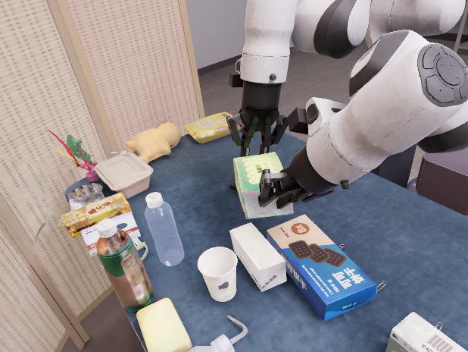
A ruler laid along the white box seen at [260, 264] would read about 14.1 cm.
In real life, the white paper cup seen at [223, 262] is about 10.2 cm long.
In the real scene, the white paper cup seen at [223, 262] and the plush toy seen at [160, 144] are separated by 56.4 cm, point to point.
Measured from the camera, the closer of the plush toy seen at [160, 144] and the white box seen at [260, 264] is the white box.
